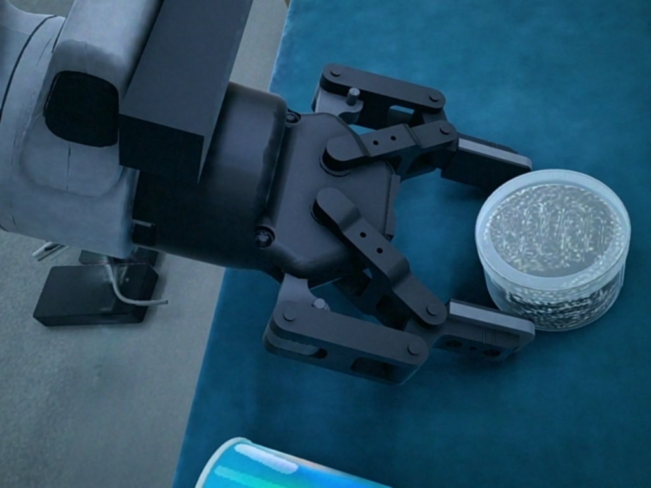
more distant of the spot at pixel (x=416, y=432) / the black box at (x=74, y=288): the black box at (x=74, y=288)
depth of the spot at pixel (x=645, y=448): 26.5 centimetres
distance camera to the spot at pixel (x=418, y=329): 27.1 centimetres
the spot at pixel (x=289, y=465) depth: 26.0 centimetres
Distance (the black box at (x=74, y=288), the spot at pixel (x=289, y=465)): 119.9 centimetres
